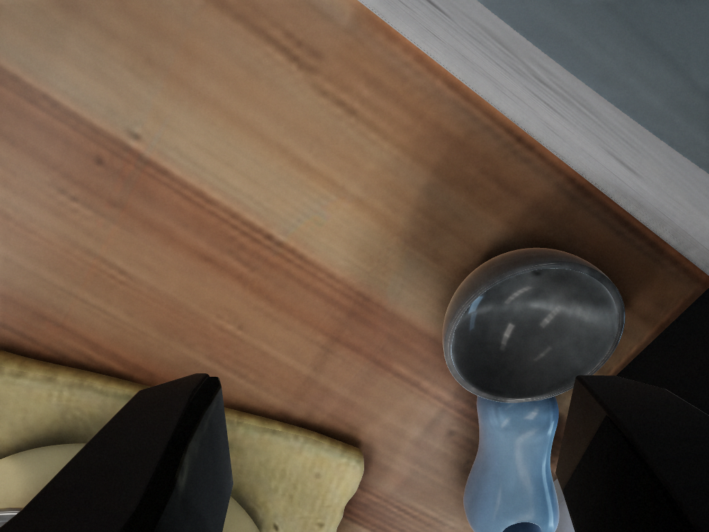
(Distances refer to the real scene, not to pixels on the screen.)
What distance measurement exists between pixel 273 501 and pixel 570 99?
146 mm

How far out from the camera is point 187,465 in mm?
68

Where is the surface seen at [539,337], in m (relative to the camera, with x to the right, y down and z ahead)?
(0.042, 0.016, 0.132)

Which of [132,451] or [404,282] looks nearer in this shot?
[132,451]

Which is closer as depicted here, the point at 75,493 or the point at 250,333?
the point at 75,493

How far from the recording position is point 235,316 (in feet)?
0.43

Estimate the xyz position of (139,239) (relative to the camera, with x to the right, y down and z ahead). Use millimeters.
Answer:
(-46, -6, 124)

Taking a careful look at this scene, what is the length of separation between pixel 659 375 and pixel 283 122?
0.327 feet

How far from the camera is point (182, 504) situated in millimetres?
65

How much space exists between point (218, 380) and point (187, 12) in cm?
6.8

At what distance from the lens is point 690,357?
127 mm

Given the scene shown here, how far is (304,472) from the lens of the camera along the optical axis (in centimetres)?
14.5

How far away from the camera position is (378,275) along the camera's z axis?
0.424 feet

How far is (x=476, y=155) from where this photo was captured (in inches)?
4.67

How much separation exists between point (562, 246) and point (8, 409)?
13.1 cm

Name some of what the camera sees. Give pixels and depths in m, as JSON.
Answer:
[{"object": "grey scoop", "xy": [503, 350], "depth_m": 0.132}]

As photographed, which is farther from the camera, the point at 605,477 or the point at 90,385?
the point at 90,385

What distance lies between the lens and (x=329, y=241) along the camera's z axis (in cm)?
12.6
